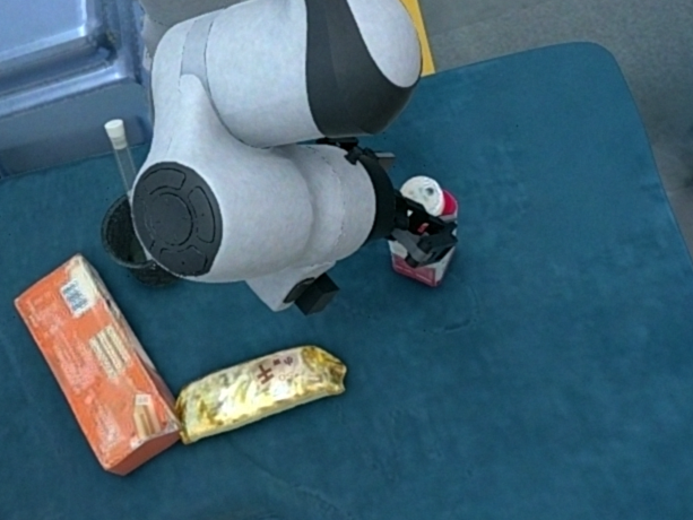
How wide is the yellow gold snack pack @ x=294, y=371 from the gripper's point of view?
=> 0.059 meters
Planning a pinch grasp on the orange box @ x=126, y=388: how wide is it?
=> 0.092 meters
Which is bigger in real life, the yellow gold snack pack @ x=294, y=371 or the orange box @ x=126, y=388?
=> the orange box
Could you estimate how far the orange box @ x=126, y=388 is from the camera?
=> 0.883 meters
